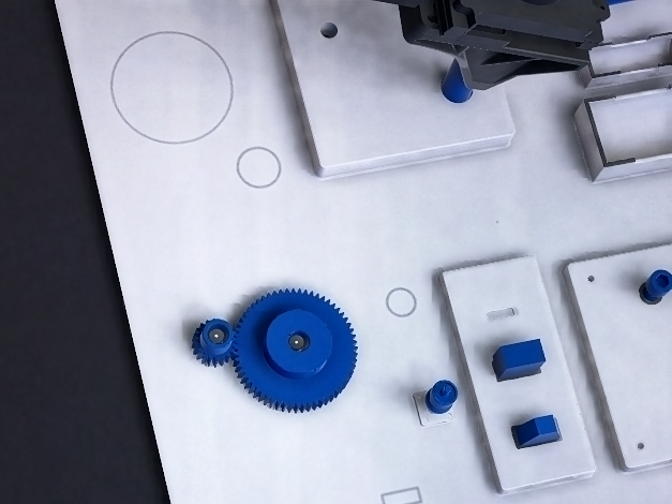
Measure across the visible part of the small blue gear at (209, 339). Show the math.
Real size ≈ 2.2 cm
Endpoints: (194, 333), (234, 351)
Size in pixels = sqrt((234 - 194)^2 + (351 - 333)^2) = 44 px
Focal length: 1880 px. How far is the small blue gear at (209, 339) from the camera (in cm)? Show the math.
Depth = focal length * real size / size in pixels = 1880 * 2.2 / 44 = 94.0 cm
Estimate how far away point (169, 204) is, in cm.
95.5
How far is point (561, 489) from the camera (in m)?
0.939
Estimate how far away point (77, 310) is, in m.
0.940
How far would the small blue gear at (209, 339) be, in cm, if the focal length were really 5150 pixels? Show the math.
Depth = focal length * real size / size in pixels = 5150 * 2.2 / 44 = 257.5 cm
